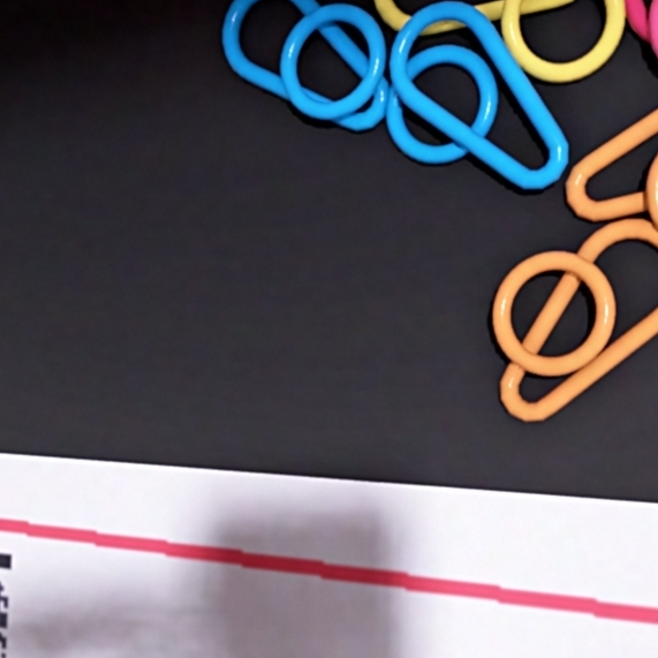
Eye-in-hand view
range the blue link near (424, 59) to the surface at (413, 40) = 0.005 meters
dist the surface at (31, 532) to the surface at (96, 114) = 0.102 meters
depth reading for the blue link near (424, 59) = 0.272 meters
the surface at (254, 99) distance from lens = 0.292 meters
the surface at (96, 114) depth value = 0.310 meters
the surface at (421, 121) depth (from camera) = 0.275 meters
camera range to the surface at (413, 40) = 0.270 meters
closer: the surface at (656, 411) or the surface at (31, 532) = the surface at (656, 411)
